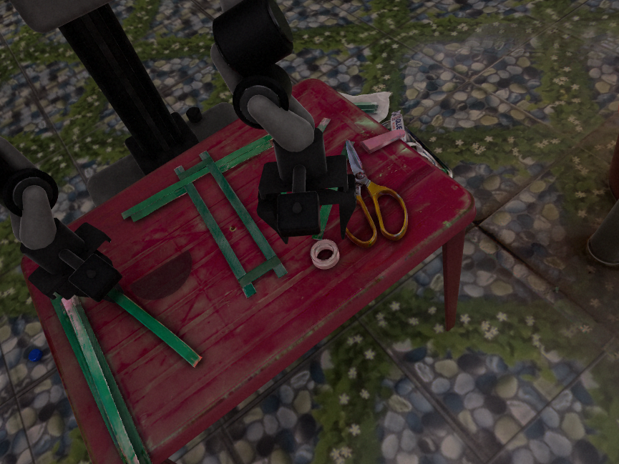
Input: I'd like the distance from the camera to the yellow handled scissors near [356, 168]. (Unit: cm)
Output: 73.1cm
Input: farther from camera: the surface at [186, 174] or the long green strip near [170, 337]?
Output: the surface at [186, 174]
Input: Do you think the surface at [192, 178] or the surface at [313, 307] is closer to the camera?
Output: the surface at [313, 307]
